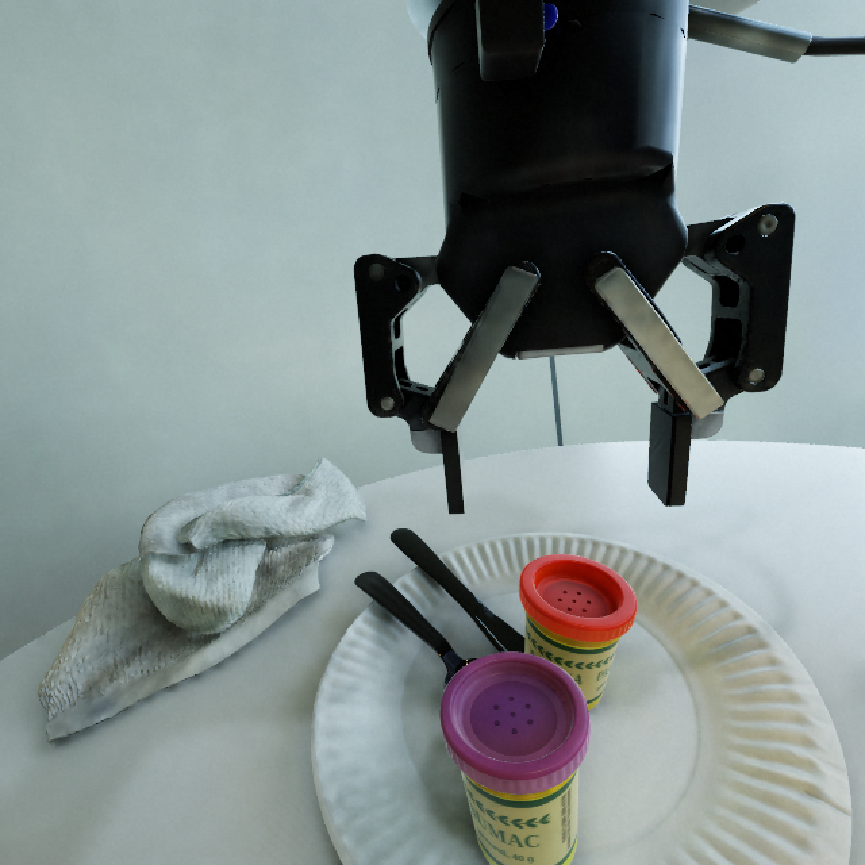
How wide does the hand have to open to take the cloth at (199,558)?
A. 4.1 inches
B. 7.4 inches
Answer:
A
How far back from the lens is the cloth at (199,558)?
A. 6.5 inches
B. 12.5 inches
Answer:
B
